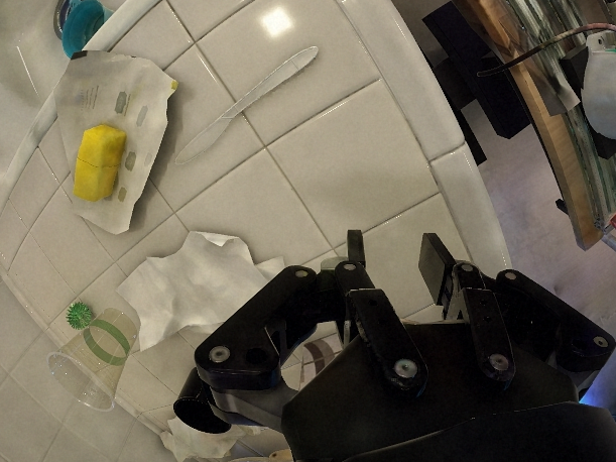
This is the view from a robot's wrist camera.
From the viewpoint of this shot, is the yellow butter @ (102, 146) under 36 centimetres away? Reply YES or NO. YES.
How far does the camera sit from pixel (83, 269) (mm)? 334 millimetres.
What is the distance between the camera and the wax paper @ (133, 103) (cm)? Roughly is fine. 25 centimetres.
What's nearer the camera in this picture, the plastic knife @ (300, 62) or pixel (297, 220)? The plastic knife @ (300, 62).
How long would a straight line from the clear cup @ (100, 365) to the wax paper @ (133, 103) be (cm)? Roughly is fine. 26 centimetres.
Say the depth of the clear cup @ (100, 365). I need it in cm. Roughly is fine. 27 centimetres.
